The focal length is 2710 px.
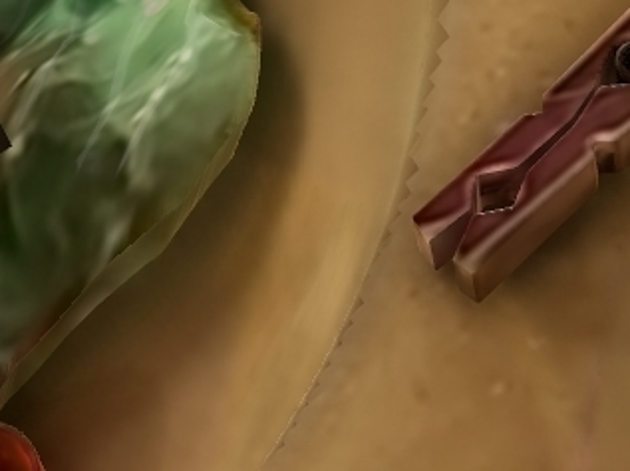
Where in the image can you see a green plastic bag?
(92, 175)

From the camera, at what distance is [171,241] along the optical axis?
0.608 metres

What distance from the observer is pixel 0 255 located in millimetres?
597

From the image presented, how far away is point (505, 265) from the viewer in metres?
0.414

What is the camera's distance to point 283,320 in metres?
0.553

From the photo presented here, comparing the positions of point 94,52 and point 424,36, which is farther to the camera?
point 94,52

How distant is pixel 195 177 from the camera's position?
57.3 cm

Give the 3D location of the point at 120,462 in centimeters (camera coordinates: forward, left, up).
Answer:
(58.7, 4.2, -4.9)

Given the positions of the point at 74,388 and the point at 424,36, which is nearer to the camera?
the point at 424,36

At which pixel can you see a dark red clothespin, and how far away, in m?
(551,159), 0.417 m

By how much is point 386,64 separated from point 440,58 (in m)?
0.064

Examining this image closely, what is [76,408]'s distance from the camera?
0.606 meters

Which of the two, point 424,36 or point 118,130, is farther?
point 118,130

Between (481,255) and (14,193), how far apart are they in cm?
20.8

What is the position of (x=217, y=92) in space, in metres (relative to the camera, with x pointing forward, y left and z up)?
(0.568, 0.020, 0.030)

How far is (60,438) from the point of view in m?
0.603

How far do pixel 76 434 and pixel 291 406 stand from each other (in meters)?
0.094

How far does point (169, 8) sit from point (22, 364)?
84 mm

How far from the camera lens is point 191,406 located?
0.578 m
